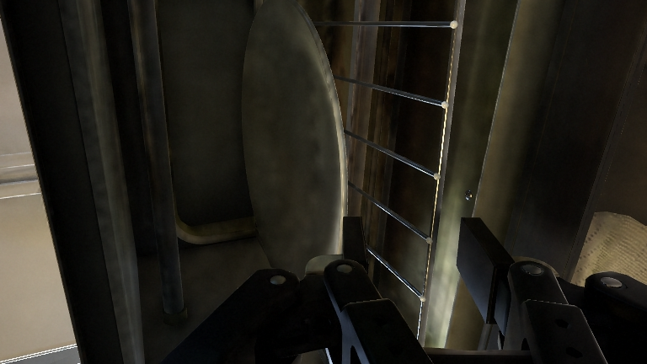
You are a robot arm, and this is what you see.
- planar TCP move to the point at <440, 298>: 0.033 meters to the right and 0.070 meters down
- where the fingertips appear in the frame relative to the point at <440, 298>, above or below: above
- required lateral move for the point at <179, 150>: left
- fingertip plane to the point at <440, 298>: 0.066 meters
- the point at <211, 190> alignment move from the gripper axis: 0.129 meters to the left and 0.047 meters down
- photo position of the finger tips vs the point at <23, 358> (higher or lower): higher
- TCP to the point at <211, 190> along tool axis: 0.185 meters
